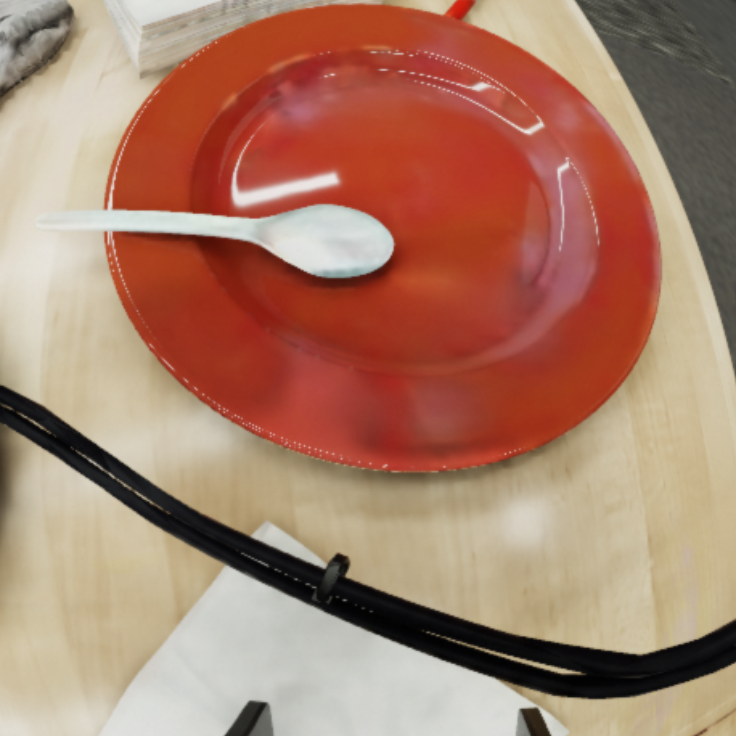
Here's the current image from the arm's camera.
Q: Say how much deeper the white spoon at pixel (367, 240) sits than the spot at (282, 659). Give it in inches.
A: 1.7
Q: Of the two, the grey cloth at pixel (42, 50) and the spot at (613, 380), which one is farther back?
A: grey cloth at pixel (42, 50)
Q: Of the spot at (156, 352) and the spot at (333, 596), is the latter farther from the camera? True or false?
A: False
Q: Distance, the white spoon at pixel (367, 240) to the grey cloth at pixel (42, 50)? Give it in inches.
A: 10.2
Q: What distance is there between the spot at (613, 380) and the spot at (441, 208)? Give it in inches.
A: 4.3
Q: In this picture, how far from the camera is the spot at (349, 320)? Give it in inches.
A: 7.4
